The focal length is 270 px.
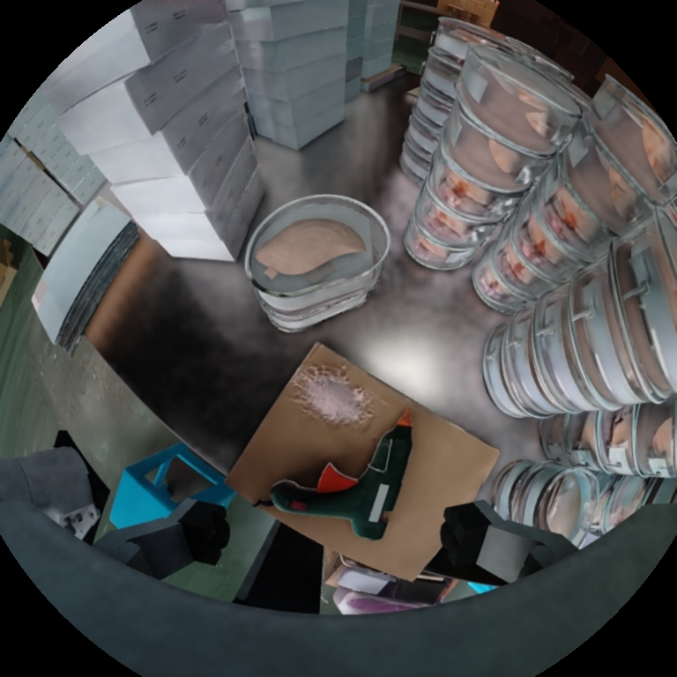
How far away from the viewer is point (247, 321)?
0.386 metres

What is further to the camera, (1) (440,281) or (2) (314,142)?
(2) (314,142)

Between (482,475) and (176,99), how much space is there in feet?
1.948

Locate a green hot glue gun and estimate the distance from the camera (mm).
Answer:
(357, 507), 290 mm

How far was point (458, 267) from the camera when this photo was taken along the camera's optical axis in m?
0.415

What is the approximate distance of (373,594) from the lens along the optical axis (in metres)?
0.499

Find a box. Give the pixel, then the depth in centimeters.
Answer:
(184, 192), 24.3 centimeters

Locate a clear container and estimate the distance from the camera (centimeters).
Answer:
(340, 244), 27.9 centimeters

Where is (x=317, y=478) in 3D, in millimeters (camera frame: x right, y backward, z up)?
(-28, -328, -188)

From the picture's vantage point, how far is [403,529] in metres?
0.310

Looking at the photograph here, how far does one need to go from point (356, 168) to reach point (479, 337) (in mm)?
394

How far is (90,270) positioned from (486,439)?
0.744m

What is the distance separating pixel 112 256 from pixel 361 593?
38.24 inches

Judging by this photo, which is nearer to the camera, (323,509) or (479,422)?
(323,509)

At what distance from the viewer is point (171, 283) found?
0.400 m

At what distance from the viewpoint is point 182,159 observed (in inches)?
7.96

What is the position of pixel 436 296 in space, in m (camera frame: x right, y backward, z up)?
(0.154, -0.401, 0.066)

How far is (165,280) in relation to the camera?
15.80 inches

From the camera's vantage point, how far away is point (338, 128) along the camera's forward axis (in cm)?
50.2

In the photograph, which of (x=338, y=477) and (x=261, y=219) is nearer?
(x=338, y=477)
